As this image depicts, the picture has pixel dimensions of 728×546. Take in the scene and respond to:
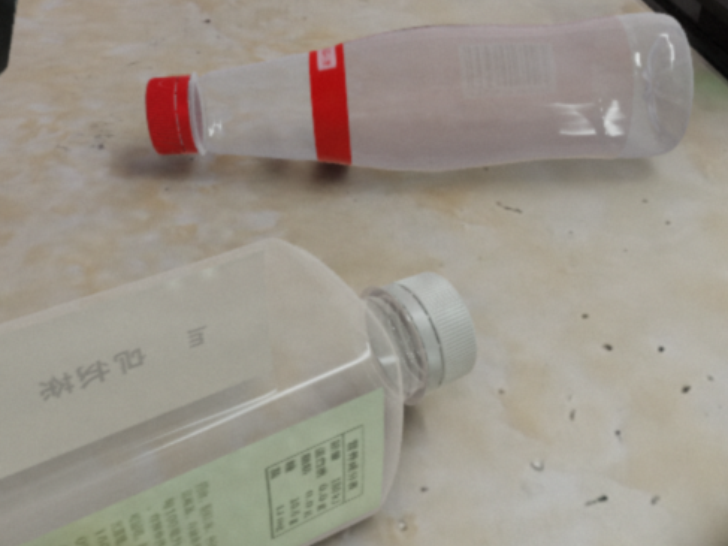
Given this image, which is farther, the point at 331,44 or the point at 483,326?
the point at 331,44

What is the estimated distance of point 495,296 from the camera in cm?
28.0

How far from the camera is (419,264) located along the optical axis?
296 mm

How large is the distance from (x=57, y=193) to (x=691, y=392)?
0.779ft

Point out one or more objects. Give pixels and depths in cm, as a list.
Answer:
- clear plastic bottle [645, 65]: 31.1 cm

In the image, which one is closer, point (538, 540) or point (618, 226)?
point (538, 540)

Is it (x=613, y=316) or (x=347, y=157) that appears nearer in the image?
(x=613, y=316)

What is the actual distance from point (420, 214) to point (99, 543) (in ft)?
0.62

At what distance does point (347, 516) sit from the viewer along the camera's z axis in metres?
0.20

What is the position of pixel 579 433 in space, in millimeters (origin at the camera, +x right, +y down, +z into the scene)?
(58, 43, 231)

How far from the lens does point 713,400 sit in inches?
9.47

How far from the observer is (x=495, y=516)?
0.687ft

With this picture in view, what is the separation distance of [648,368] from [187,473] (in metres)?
0.15

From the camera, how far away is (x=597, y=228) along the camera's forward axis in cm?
31.3

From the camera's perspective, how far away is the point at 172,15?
49.4 cm

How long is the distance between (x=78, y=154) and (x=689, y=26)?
1.144ft

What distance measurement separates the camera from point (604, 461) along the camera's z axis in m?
0.22

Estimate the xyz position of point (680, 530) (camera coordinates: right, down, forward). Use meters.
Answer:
(0.076, 0.062, 0.205)
